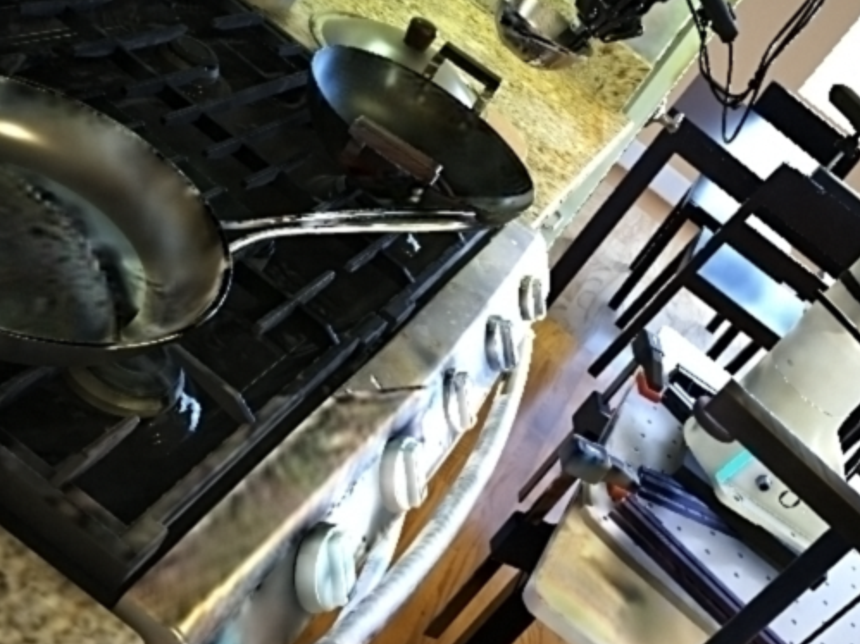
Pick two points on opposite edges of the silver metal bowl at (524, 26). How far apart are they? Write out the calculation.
Actual size ≈ 11.3 cm
Opposite edges: (496, 3), (575, 62)
Size in pixels = sqrt((575 - 496)^2 + (62 - 3)^2) = 99 px
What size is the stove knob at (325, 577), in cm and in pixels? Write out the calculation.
Actual size ≈ 5.6 cm
Opposite edges: (325, 521), (325, 610)
Size in pixels = 610 - 521 = 89 px
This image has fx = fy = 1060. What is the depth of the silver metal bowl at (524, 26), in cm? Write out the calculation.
Depth = focal length * actual size / size in pixels = 1060 * 11.3 / 99 = 121.0 cm
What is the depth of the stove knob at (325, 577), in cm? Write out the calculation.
Depth = focal length * actual size / size in pixels = 1060 * 5.6 / 89 = 66.7 cm
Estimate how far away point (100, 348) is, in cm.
59.9
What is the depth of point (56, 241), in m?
0.712
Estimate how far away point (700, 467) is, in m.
1.192
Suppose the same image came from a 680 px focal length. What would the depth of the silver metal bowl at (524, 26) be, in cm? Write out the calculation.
Depth = focal length * actual size / size in pixels = 680 * 11.3 / 99 = 77.6 cm
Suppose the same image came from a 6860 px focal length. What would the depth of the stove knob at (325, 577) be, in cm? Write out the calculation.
Depth = focal length * actual size / size in pixels = 6860 * 5.6 / 89 = 431.6 cm
